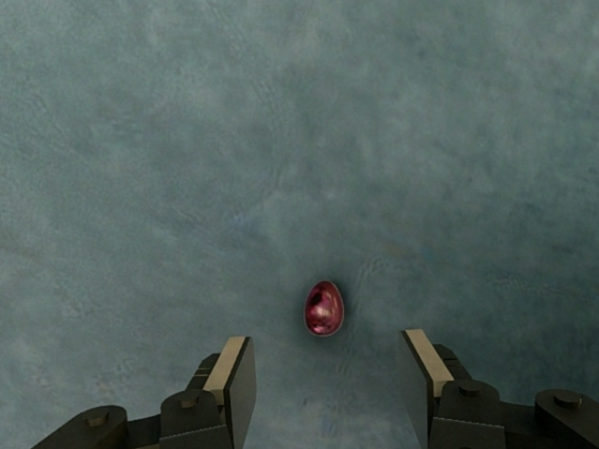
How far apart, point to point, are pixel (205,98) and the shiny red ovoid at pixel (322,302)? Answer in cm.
9.6 cm
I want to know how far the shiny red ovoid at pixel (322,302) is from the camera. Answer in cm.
19.2 cm
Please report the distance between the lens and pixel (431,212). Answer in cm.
20.1 cm
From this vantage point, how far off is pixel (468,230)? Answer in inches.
7.9 in
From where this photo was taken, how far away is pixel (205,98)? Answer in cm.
19.8 cm
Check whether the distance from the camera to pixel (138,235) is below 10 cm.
no
